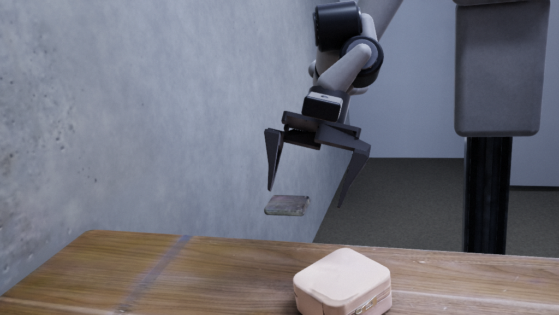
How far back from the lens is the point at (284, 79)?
206.3 cm
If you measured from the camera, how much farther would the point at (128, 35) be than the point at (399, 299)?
41.8 cm
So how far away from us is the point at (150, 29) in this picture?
113.7 cm
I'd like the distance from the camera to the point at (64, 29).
87.9 cm
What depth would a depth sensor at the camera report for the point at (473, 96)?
100.9 cm
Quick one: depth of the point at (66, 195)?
88.1 cm
